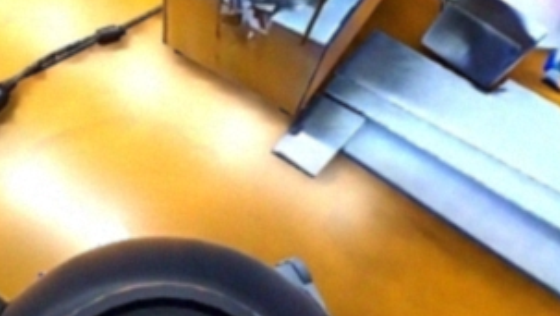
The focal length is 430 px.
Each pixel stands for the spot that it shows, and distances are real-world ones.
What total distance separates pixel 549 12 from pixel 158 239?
1.484 feet

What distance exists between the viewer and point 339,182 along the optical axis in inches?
12.98

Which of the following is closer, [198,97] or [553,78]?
[198,97]

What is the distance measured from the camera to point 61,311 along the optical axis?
7.0cm

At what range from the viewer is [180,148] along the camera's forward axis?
312 mm

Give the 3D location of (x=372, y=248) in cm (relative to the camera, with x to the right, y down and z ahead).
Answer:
(5.6, 6.2, 30.9)

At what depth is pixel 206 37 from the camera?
1.057 feet

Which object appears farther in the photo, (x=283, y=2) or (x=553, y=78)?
(x=553, y=78)

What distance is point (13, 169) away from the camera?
27.1 cm

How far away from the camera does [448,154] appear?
1.121 ft

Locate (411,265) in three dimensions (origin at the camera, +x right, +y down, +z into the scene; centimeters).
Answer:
(8.0, 7.2, 31.0)

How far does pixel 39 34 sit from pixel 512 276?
39.5cm

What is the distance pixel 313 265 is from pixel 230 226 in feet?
0.20

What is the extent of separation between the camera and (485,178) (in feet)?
1.11

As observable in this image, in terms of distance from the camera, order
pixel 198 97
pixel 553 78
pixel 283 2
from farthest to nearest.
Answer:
pixel 553 78 > pixel 198 97 > pixel 283 2

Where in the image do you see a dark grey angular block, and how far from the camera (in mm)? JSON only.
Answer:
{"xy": [488, 26], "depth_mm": 378}

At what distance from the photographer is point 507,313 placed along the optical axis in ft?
1.01

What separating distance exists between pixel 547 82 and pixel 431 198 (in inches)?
6.33
